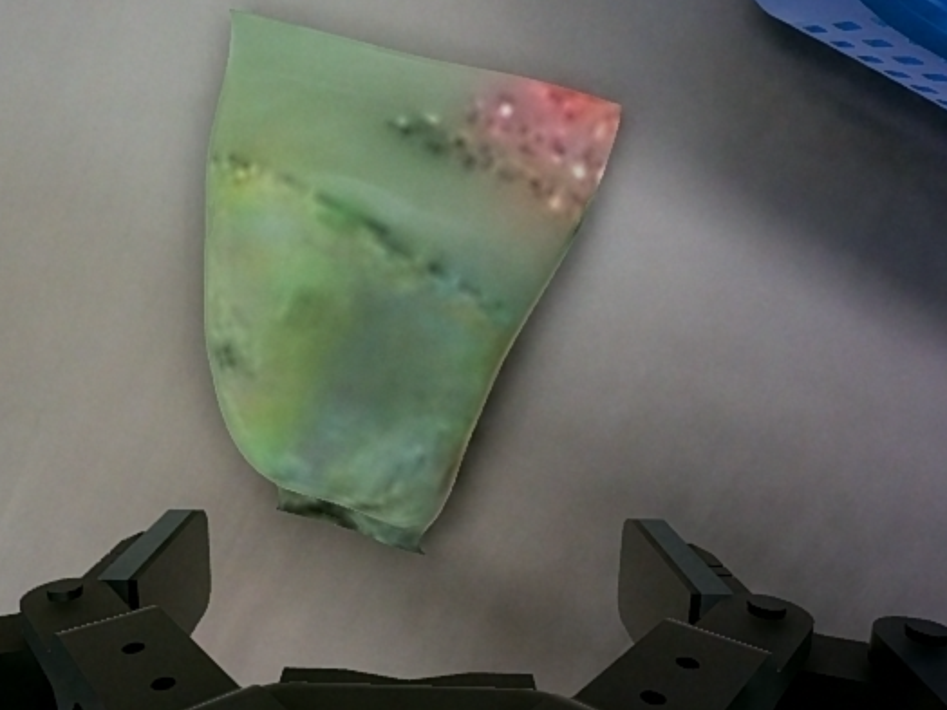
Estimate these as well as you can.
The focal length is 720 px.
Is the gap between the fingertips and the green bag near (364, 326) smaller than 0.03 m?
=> no
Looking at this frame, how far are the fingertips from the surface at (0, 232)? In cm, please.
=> approximately 14.6 cm
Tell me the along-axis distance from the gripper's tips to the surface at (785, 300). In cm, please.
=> approximately 6.1 cm
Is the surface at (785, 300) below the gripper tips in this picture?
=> no
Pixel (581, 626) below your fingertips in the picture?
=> yes
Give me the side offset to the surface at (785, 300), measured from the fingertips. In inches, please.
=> right by 4.0 in
